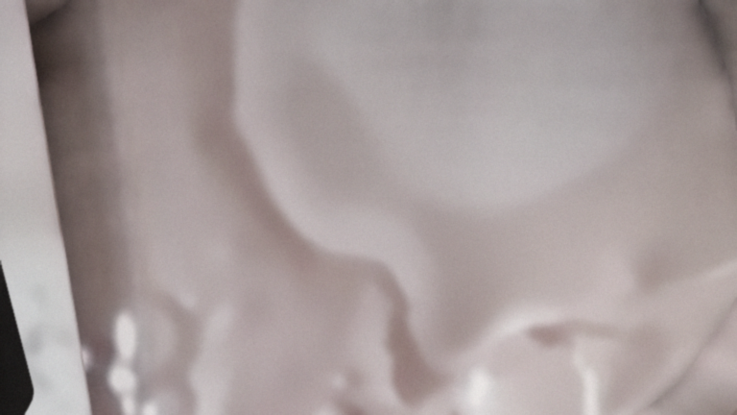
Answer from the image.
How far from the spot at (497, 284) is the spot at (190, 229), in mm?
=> That's roughly 77 mm.
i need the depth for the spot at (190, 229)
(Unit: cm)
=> It's roughly 18.5 cm from the lens.
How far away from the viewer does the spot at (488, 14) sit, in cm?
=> Somewhere near 18.3 cm.
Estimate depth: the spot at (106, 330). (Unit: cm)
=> Roughly 18.9 cm.
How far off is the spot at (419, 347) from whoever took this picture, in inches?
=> It's about 7.8 in away.
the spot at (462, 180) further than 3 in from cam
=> Yes
